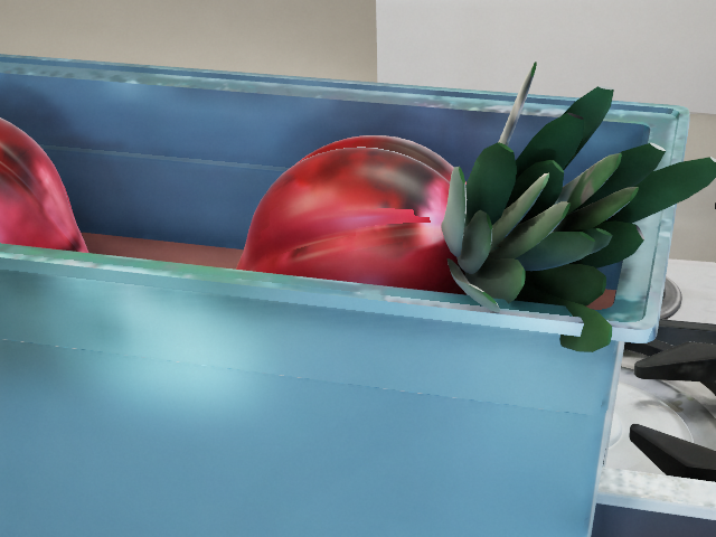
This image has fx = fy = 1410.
- From the camera's viewpoint, is point (141, 523) closer in than the red vegetable near (509, 247)? Yes or no?
- No.
- From the camera's viewpoint, is point (704, 251) closer in than point (680, 292)? Yes or no?
- No.
- From the camera's viewpoint, is point (299, 459) closer in than point (215, 75)? Yes or no?
- Yes.
- Please report the distance between the lens and point (242, 473).
- Approximately 29.1 centimetres.
- What's the distance between the red vegetable near (509, 247) and point (704, 251)?
- I'd say 164.0 centimetres.
- Along the viewing direction, how far away is point (709, 518)?
- The camera is 30.5 centimetres from point (709, 518).
- What's the spatial distance between point (299, 459) and point (215, 75)?
- Close to 10.9 centimetres.
- What is the Euclidean distance between point (141, 523) and point (709, 518)?
- Roughly 12.4 centimetres in a straight line.
